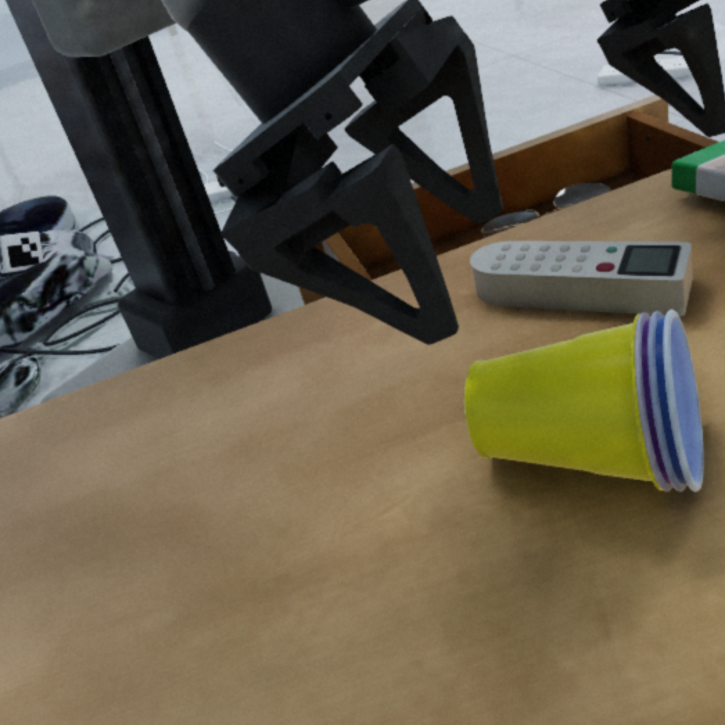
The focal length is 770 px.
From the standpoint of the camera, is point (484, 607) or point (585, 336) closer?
point (484, 607)

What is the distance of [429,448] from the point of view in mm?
398

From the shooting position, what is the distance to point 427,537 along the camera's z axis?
35.4 centimetres

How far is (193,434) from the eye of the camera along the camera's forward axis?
45.1 centimetres

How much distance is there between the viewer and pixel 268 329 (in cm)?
52.4

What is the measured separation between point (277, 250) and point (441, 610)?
0.162m

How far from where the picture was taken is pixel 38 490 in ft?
1.453

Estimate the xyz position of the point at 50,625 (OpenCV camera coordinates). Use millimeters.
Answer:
(-146, 122, 362)

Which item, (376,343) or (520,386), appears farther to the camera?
(376,343)

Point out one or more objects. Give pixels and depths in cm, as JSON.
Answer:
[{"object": "white remote control", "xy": [609, 289], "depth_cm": 44.1}]

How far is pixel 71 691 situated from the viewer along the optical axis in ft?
1.088

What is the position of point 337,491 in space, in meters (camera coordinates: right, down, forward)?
(-0.013, 0.062, 0.388)

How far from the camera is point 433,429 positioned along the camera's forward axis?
1.340ft

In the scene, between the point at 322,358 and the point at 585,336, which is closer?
the point at 585,336

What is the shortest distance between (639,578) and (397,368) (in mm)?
183

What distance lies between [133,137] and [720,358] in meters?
0.668

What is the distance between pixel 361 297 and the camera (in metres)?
0.281
